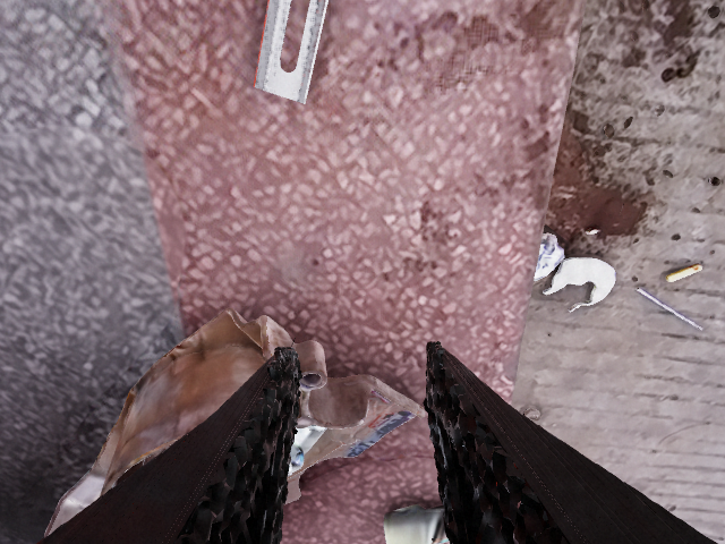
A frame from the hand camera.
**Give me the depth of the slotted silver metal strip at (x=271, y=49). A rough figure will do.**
15 cm from the camera.

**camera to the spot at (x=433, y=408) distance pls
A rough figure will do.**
That's 9 cm.

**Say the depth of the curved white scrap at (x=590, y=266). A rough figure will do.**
The curved white scrap at (x=590, y=266) sits about 36 cm away.

